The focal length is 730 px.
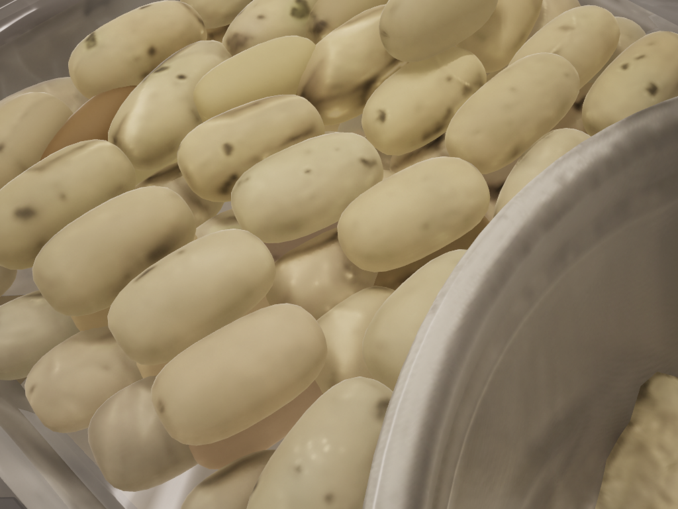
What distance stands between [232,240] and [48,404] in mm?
78

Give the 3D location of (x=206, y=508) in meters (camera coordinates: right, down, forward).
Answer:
(-0.037, 0.072, 0.207)

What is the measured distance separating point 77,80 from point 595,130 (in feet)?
0.654

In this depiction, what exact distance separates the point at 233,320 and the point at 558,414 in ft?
0.327

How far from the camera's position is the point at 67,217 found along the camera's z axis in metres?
0.236

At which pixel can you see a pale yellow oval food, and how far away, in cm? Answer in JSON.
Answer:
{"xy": [271, 371], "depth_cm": 20.5}

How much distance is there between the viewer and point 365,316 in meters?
0.235

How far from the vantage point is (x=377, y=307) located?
9.34 inches

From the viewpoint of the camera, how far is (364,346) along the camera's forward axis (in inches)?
8.69

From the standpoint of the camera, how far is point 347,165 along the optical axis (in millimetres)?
244

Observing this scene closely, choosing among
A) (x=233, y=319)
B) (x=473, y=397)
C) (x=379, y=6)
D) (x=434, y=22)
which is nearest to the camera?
(x=473, y=397)

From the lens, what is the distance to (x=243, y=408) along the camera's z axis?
7.97 inches

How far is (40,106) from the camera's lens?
0.267 metres

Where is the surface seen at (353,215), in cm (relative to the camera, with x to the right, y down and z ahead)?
(0.5, -1.3, 23.5)

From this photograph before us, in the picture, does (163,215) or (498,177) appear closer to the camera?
(163,215)

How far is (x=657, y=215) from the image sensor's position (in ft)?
0.593

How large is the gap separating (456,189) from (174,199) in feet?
0.302

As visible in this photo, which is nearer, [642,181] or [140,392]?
[642,181]
